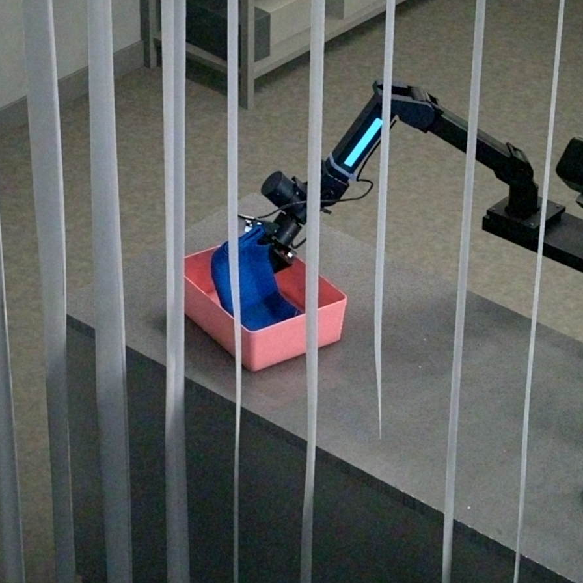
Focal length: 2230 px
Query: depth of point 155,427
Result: approx. 4.55 meters
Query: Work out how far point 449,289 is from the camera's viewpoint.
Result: approx. 4.67 meters
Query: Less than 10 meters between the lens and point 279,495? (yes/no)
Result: yes
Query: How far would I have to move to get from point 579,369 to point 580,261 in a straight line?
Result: approx. 0.25 meters
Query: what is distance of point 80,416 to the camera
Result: approx. 4.71 meters
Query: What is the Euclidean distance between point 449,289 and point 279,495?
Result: approx. 0.61 meters
